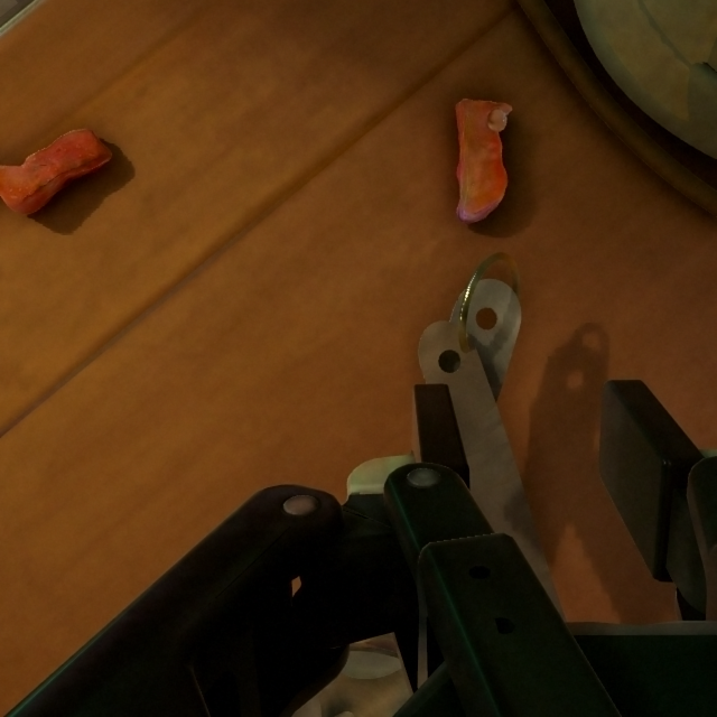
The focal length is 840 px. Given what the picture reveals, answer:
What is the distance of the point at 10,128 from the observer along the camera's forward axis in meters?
0.226

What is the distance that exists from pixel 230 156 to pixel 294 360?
5.9cm

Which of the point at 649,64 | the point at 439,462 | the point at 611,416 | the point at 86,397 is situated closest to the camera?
the point at 439,462

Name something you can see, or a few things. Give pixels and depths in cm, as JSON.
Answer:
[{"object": "metal measuring cup", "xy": [497, 362], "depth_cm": 20.5}]

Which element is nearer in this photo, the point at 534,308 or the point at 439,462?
the point at 439,462

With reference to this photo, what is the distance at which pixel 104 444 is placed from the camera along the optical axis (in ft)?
0.745

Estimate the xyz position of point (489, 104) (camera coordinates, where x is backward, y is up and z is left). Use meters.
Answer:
(-0.223, 0.068, -0.035)

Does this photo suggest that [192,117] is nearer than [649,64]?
No

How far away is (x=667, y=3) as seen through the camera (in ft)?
0.598

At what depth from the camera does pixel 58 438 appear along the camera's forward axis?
0.226 m

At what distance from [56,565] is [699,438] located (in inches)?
7.13

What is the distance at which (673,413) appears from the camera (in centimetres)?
23.6

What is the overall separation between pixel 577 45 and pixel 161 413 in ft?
0.507

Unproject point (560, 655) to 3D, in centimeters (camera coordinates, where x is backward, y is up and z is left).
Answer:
(-7.9, -2.8, -1.9)

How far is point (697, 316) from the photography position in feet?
0.777

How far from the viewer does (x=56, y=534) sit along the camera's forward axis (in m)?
0.226

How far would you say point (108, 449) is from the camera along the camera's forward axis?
0.227 m
